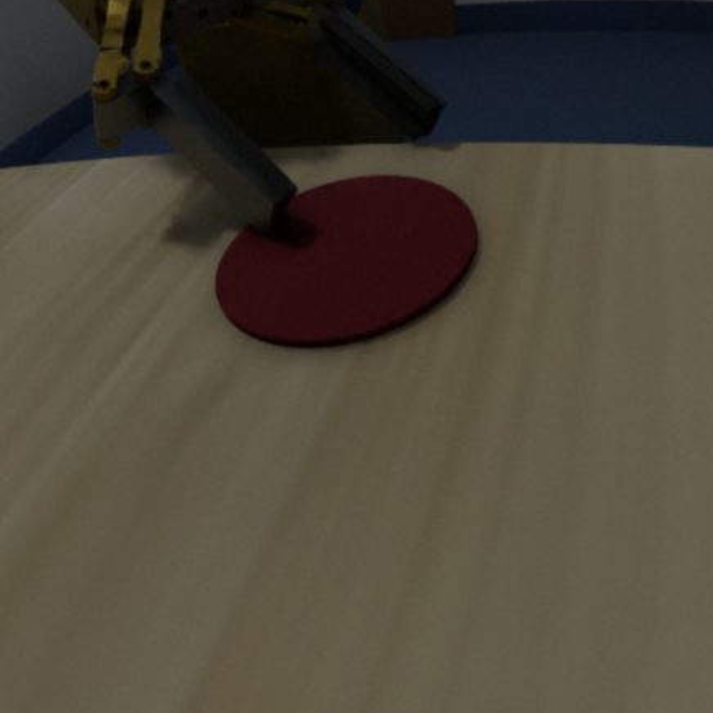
Going straight from the point at 147,0 to the red round coaster at 342,264 covers 14 cm.
Subtracting the depth of the red round coaster at 342,264 from that of the point at 128,251 gives 5 cm.
In camera coordinates, the point at 682,484 has a depth of 12 cm.
